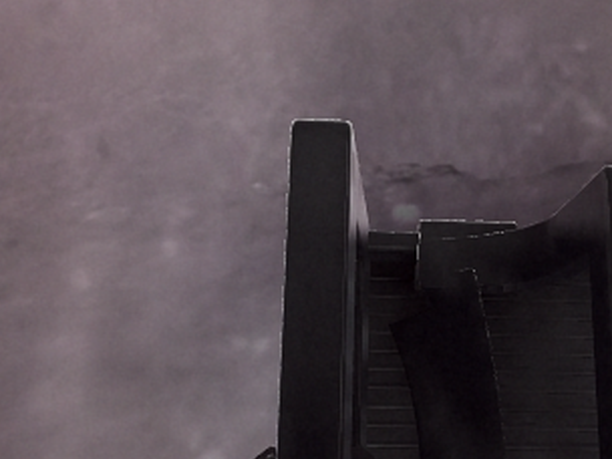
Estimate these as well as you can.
the point at [367, 79]–the point at [158, 188] distance (mm) = 72
estimated depth of the point at [508, 176] (mm) = 236
depth to the point at [393, 383] (mm) = 177
camera-to-point at [33, 323] distance (mm) = 229
